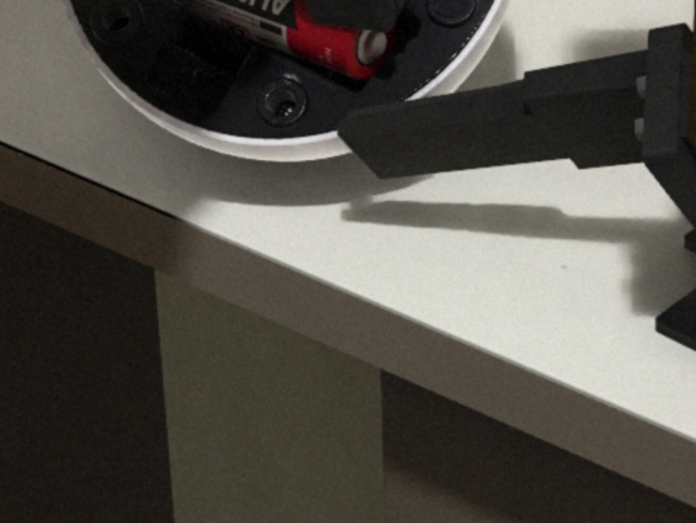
<question>Taking depth into account, what's the distance between the point at (x=157, y=471) and the point at (x=26, y=32) in metres?</question>
<answer>0.637 meters</answer>
<question>Taking depth into account, what's the distance between the point at (x=341, y=101) and the point at (x=123, y=178) in metres?</question>
<answer>0.052 meters</answer>
<question>Taking depth into account, what's the distance between the point at (x=258, y=514) and the point at (x=226, y=311) in metres?</question>
<answer>0.106 meters</answer>
<question>Please tell me the depth of the point at (x=157, y=471) as seen from the camera. [metres]</question>
<answer>1.247 meters</answer>
<question>Please report the distance between the lens and the point at (x=341, y=101). [metres]</question>
<answer>0.550 meters</answer>
